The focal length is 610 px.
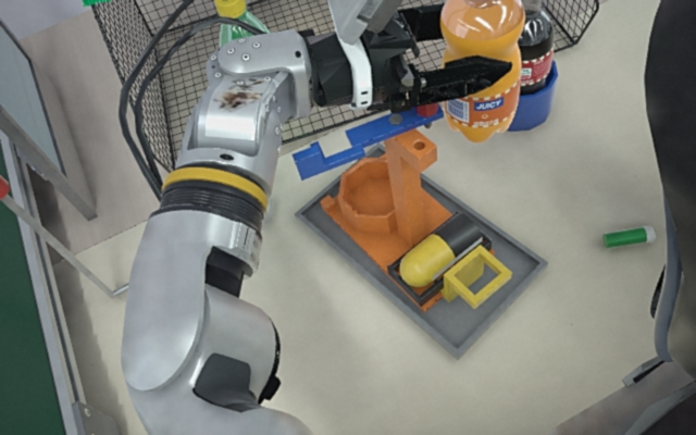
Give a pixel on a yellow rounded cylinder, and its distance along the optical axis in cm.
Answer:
[418,259], 55.0 cm

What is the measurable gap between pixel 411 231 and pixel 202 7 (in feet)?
1.680

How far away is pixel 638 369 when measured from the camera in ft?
0.841

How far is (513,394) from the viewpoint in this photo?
516mm

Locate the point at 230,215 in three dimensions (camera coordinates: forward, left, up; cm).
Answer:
(33.8, 6.6, 0.1)

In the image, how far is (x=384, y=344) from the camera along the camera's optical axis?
55.7 centimetres

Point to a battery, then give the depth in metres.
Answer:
(613,243), 0.564 metres

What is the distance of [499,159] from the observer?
2.130ft

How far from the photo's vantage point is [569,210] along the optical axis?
0.603 m

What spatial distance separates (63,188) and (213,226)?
386mm

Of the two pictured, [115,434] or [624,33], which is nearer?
[115,434]

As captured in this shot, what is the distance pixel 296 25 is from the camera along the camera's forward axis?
0.816 m

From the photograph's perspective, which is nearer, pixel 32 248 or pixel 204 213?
pixel 204 213

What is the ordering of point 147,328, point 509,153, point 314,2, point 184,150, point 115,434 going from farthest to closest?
point 314,2 → point 509,153 → point 115,434 → point 184,150 → point 147,328

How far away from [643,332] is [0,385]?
55.0cm

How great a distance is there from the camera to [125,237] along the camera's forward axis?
670 millimetres

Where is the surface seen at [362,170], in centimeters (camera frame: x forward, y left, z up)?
(63.0, -1.5, 4.9)

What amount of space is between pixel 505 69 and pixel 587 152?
253 mm

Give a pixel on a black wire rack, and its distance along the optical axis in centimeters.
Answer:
(100, 23), 58.9 centimeters

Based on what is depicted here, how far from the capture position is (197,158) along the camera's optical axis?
0.352m
